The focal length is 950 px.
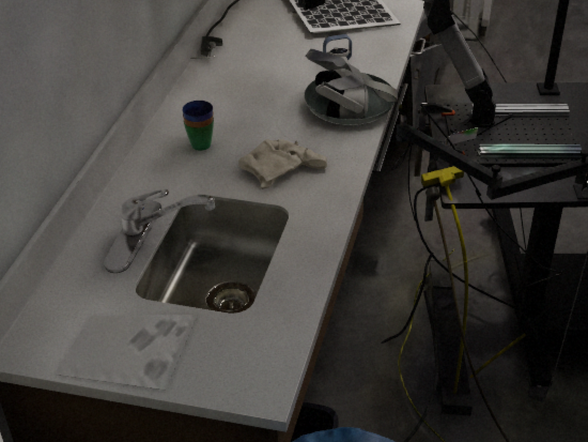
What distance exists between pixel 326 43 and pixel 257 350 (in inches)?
45.52

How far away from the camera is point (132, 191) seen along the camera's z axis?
7.688 feet

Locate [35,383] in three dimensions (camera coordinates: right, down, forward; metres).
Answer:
(-0.509, 0.321, 1.884)

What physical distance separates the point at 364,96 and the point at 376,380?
3.136 ft

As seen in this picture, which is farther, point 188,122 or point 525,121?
point 525,121

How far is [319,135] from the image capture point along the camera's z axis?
99.11 inches

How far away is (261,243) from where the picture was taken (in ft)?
7.809

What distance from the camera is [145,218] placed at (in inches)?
84.69

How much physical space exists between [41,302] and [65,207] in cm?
23.7

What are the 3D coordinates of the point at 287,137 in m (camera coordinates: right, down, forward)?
(-0.018, -0.219, 2.512)

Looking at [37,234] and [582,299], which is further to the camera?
[582,299]

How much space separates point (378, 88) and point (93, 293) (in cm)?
95.8

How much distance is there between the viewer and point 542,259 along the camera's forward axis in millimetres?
2857

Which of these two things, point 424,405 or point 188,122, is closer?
point 188,122

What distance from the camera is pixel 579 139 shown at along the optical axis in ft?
8.616

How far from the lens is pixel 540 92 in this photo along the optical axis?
9.187ft

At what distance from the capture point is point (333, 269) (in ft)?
6.903
